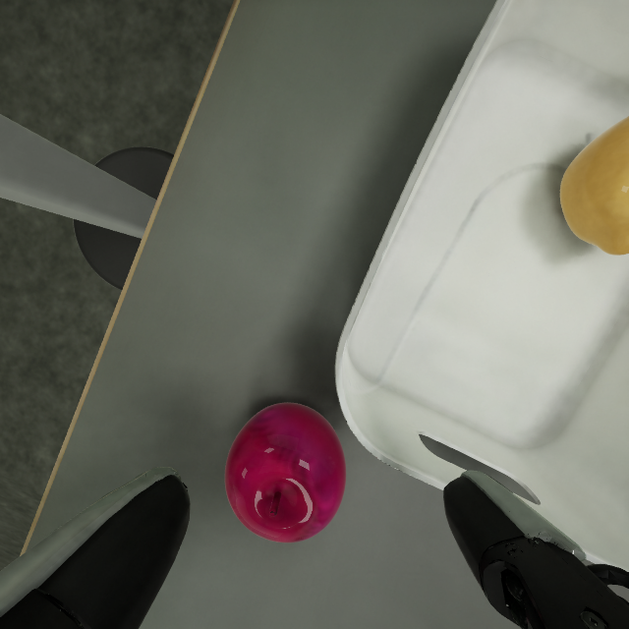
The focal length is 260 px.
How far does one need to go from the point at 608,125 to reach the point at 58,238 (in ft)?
4.819

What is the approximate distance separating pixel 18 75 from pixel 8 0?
25.2cm

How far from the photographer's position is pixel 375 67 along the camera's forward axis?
0.602 feet

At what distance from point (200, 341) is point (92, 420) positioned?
0.117 meters

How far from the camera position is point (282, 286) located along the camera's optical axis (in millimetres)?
200

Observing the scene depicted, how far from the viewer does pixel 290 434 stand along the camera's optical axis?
149mm

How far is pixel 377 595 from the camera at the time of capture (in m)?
0.220

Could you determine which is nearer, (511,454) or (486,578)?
(486,578)

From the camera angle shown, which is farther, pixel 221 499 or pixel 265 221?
pixel 221 499

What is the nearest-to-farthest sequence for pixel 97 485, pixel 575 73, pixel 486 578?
pixel 486 578 < pixel 575 73 < pixel 97 485

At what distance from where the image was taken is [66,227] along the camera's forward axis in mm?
994

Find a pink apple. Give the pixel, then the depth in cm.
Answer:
[293,447], 14.4 cm

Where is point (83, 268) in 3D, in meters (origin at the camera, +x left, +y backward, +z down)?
(0.912, -1.006, -0.180)

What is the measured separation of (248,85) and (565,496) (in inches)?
13.56

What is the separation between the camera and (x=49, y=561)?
52 millimetres

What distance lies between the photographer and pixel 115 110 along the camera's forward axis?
949 mm

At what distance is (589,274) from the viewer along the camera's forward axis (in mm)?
189

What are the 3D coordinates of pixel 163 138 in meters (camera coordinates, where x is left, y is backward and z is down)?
(0.562, -0.951, -0.657)
